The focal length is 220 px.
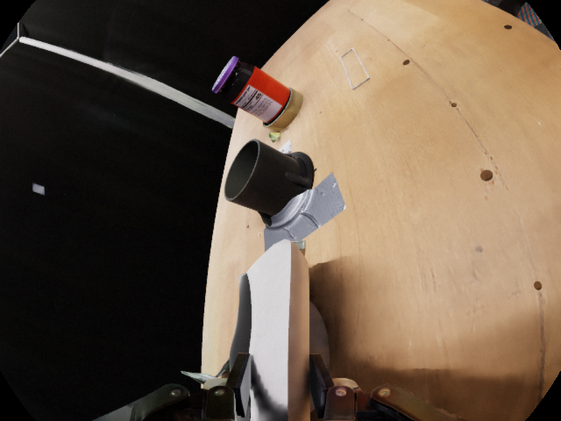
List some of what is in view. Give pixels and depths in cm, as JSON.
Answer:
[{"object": "black cup holder", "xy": [268, 193], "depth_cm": 23.7}, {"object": "jar", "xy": [261, 103], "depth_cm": 30.5}, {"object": "tape roll", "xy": [281, 119], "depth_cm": 32.6}]

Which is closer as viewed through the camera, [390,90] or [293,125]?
[390,90]

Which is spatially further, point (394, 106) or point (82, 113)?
point (82, 113)

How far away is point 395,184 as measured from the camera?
0.529ft

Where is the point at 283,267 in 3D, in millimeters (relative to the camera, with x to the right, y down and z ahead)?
(2, 30, 116)

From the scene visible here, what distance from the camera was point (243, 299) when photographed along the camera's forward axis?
162mm

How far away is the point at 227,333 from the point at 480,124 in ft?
1.235

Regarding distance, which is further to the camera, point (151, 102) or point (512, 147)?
point (151, 102)

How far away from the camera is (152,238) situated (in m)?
0.541

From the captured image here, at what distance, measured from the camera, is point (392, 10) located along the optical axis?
21.4 cm

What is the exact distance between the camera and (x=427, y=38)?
0.158 metres

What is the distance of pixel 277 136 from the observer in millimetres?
346

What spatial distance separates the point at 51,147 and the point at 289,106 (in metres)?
0.763

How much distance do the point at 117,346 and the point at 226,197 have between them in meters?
0.525

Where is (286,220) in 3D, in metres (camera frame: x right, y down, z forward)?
(0.007, 0.012, 0.255)

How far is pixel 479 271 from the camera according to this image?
0.299 feet

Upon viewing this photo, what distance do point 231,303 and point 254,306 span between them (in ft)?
0.608

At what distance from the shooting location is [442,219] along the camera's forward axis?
0.122 metres
